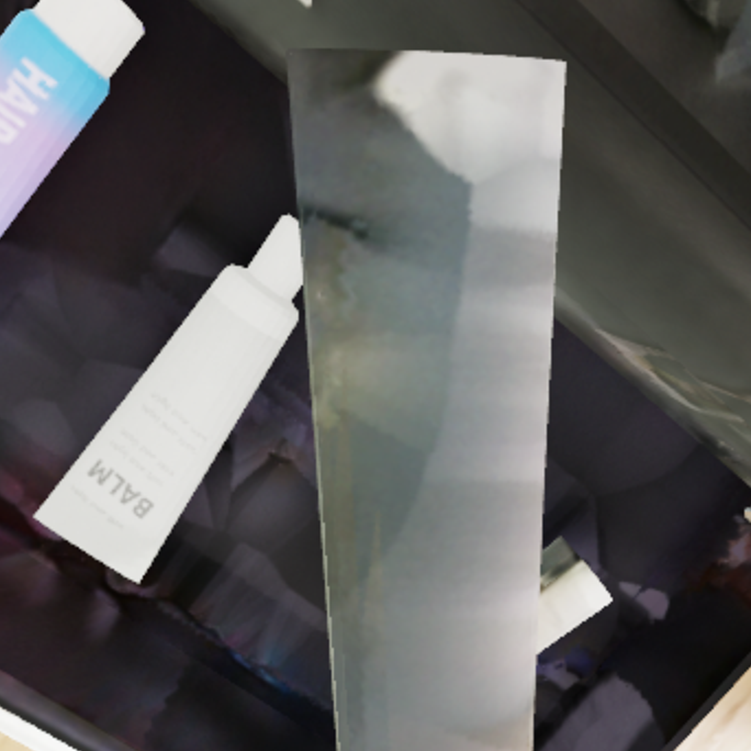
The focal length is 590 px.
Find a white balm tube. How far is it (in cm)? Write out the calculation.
Pixel: (207, 385)
Opposite edges: (134, 388), (221, 446)
Span in the image = √((221 − 134)² + (446 − 388)²) = 105 px
Actual span ≈ 3.4 cm
Distance = focal length × actual span ÷ span in the image = 590 × 3.4 ÷ 105 = 19.1 cm
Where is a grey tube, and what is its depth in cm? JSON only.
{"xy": [429, 629], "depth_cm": 7.3}
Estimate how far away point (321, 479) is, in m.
0.075
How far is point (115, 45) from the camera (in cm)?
17.4
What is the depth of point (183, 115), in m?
0.194
